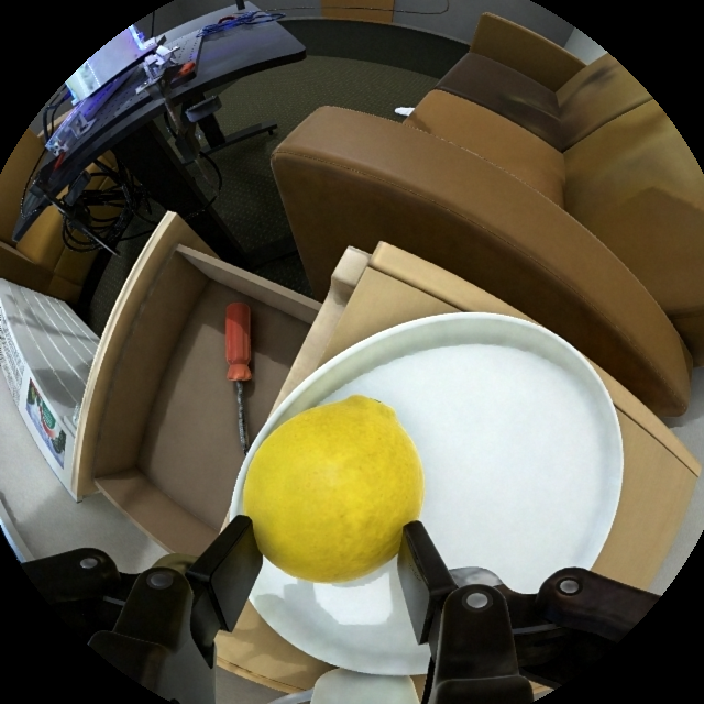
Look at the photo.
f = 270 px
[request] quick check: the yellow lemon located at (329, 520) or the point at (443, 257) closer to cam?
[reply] I'd say the yellow lemon located at (329, 520).
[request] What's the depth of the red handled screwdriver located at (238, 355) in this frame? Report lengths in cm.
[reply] I'd estimate 29.2 cm.
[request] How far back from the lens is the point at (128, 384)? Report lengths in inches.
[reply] I'd say 9.9 in.
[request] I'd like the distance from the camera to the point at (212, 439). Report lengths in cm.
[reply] Its depth is about 30.7 cm.
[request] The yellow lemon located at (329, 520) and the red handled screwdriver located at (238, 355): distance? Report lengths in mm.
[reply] They're about 264 mm apart.
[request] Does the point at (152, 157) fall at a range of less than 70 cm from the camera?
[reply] yes
